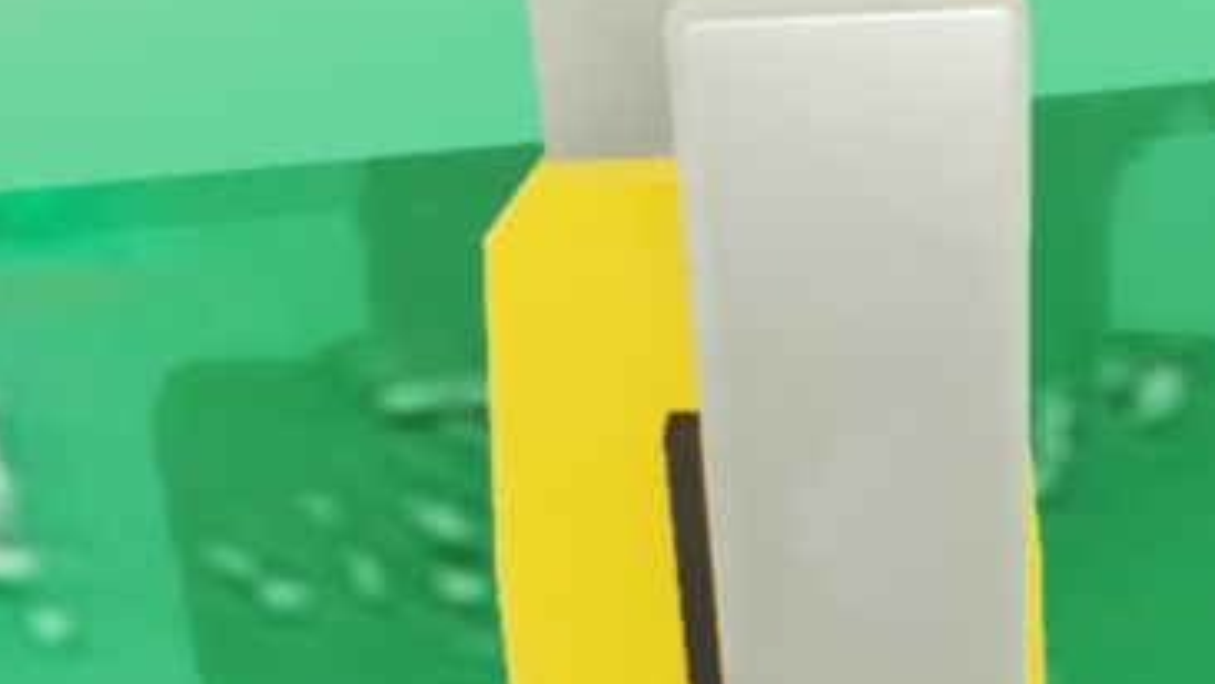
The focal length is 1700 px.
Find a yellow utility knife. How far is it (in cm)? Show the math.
Location: (735, 376)
Opposite edges: (495, 521), (1035, 508)
Size in pixels = √((1035 − 495)² + (521 − 508)²) = 540 px
Real size ≈ 2.5 cm
Depth = focal length × real size / size in pixels = 1700 × 2.5 / 540 = 7.9 cm
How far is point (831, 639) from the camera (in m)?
0.079
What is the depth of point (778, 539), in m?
0.077
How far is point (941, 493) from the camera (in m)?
0.076
